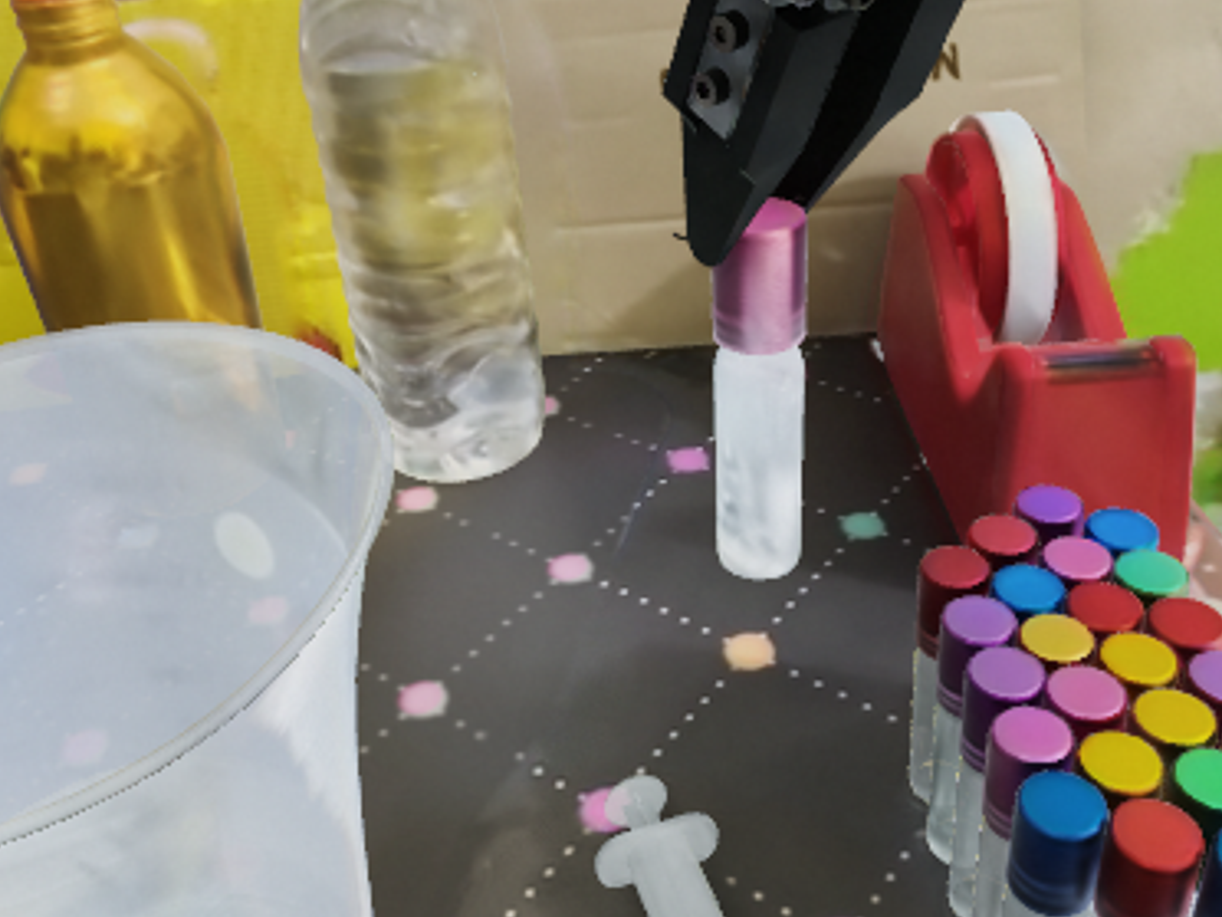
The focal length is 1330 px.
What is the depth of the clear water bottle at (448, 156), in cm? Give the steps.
Real size ≈ 6.3 cm
Edges: (325, 181), (515, 144)
Apparent size = √((515 − 325)² + (181 − 144)²) = 194 px
Depth = focal length × real size ÷ apparent size = 1330 × 6.3 ÷ 194 = 43.2 cm
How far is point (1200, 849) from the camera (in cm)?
24.4
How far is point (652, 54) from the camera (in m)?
0.51
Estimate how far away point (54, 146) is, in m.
0.41
